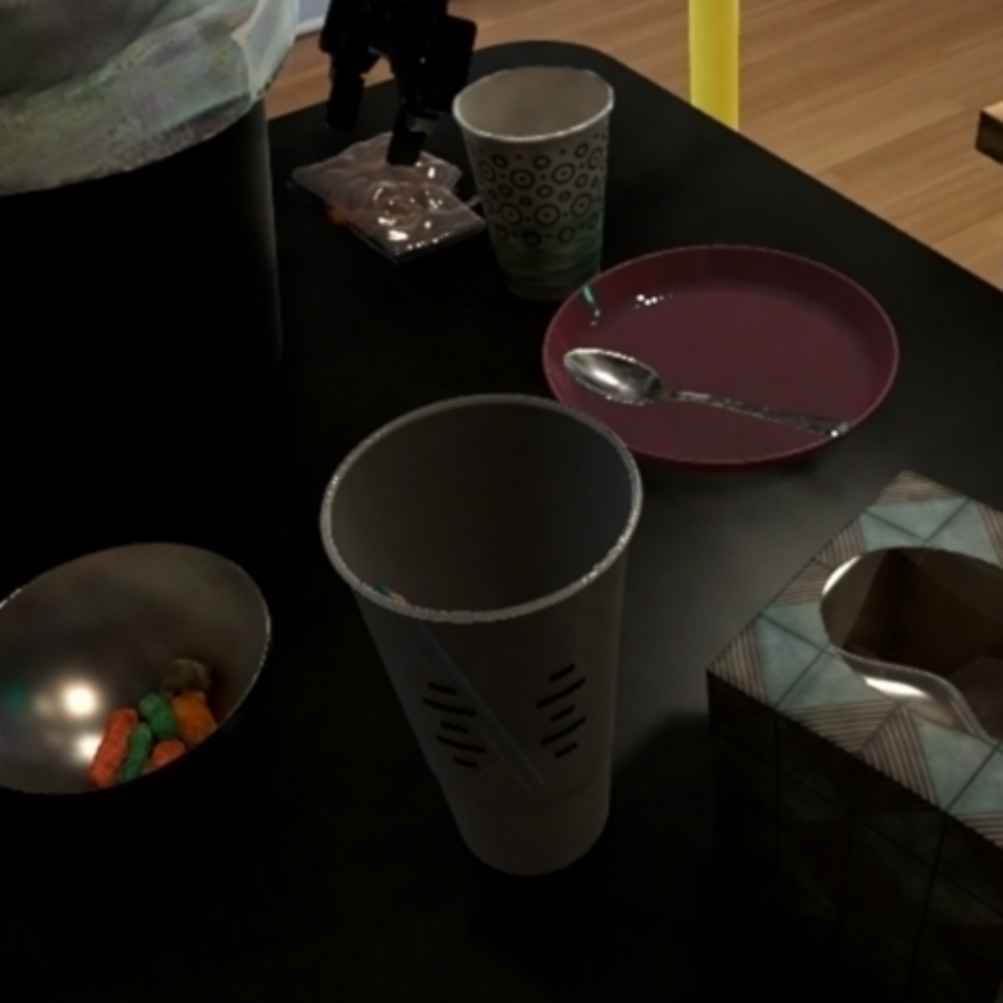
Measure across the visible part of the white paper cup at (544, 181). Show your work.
Physical size ≈ 7.3 cm
Endpoints: (481, 201), (606, 163)
Size in the image = sqrt((606 - 481)^2 + (201 - 163)^2) = 131 px
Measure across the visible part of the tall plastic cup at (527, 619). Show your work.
Physical size ≈ 8.3 cm
Endpoints: (392, 684), (625, 574)
Size in the image = sqrt((625 - 392)^2 + (684 - 574)^2) = 258 px
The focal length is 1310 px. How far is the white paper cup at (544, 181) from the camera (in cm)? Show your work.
Depth = focal length * physical size / size in the image = 1310 * 7.3 / 131 = 73.0 cm
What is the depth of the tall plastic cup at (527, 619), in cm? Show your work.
Depth = focal length * physical size / size in the image = 1310 * 8.3 / 258 = 42.1 cm
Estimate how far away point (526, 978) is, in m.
0.47
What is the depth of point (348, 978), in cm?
46.8
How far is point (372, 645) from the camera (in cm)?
58.4
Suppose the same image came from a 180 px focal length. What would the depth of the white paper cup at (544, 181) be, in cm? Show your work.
Depth = focal length * physical size / size in the image = 180 * 7.3 / 131 = 10.0 cm
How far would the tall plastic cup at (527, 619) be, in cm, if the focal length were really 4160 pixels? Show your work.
Depth = focal length * physical size / size in the image = 4160 * 8.3 / 258 = 133.8 cm
